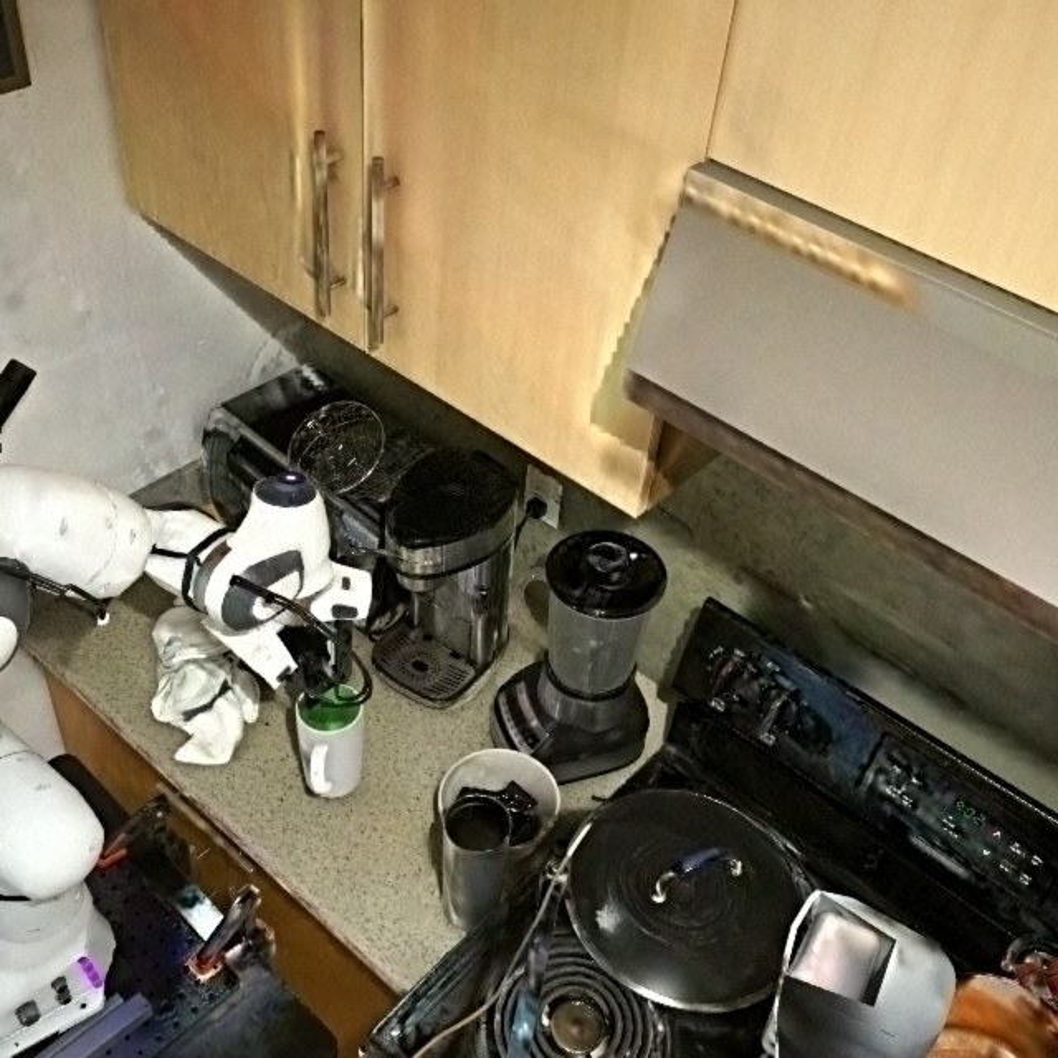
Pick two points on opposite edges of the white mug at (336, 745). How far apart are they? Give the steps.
True size ≈ 7.9 cm
Endpoints: (299, 745), (362, 745)
Apparent size = 362 - 299 = 63 px
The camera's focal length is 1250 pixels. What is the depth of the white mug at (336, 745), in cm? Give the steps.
Depth = focal length · true size / apparent size = 1250 · 7.9 / 63 = 156.7 cm
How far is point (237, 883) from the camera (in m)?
1.85
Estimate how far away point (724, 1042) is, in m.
1.44
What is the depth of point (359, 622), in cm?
187.7
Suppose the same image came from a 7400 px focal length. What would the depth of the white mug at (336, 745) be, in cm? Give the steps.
Depth = focal length · true size / apparent size = 7400 · 7.9 / 63 = 927.9 cm
